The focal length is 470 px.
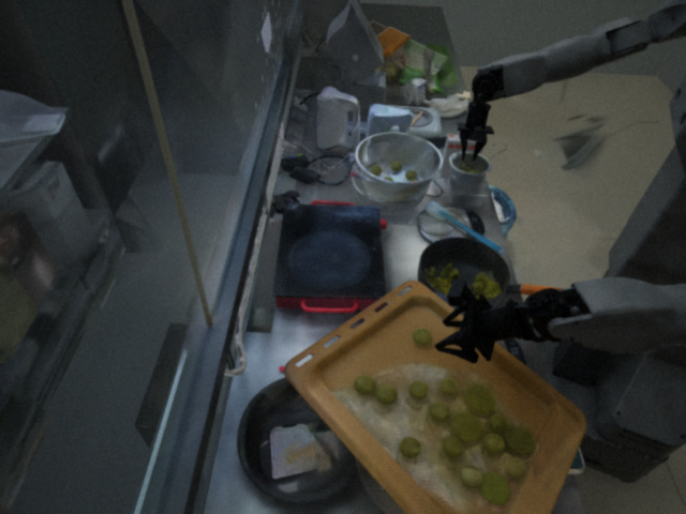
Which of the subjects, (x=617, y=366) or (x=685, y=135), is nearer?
(x=685, y=135)

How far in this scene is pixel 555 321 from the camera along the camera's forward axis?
0.72 metres

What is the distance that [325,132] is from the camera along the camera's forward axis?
1627mm

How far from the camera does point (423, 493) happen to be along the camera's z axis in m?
0.73

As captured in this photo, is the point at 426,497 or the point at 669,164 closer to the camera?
the point at 426,497

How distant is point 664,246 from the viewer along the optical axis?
116.1cm

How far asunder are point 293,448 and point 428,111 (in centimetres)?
134.1

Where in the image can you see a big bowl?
(431,161)

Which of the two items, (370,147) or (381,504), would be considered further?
(370,147)

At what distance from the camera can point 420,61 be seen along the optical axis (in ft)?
6.62

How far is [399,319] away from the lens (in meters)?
0.98

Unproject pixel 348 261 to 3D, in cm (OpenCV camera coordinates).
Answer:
(1.5, 1.2, 120.6)

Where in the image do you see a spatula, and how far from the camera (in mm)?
(434, 208), 1410 mm

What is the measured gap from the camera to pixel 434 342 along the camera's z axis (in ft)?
3.11

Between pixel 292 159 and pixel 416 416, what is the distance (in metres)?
0.98

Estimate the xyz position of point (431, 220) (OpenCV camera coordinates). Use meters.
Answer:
(0.260, -0.109, 1.387)

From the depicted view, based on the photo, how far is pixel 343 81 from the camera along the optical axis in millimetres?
1610

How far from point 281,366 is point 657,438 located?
1.18m

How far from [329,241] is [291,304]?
0.21 m
